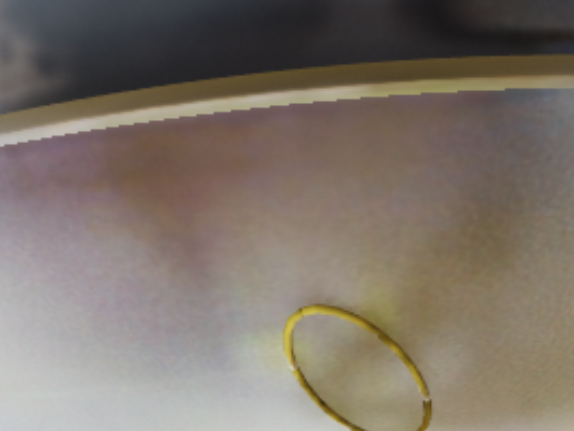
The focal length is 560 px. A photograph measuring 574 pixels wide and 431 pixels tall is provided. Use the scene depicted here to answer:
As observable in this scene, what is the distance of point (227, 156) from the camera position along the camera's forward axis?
0.088m

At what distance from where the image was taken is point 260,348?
0.363ft

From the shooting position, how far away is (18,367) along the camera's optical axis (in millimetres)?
118

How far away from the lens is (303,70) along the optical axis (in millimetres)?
92

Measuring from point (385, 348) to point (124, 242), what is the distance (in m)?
0.055

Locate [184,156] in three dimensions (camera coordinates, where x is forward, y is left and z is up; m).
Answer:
(0.088, 0.016, 0.009)

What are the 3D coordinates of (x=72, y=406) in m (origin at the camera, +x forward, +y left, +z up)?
(0.125, 0.053, -0.046)

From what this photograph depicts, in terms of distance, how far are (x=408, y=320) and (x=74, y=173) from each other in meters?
0.067

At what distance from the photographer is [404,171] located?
88mm

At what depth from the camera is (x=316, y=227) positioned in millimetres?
95

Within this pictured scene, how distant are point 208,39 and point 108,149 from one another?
0.97 inches

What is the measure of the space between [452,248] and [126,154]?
58 mm

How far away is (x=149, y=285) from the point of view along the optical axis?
10.3 cm

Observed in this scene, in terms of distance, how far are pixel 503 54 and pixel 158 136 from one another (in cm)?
5.9

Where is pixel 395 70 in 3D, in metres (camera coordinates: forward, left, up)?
(0.087, -0.017, 0.023)

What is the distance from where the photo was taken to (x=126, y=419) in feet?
0.414

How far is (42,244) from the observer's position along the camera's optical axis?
99 mm
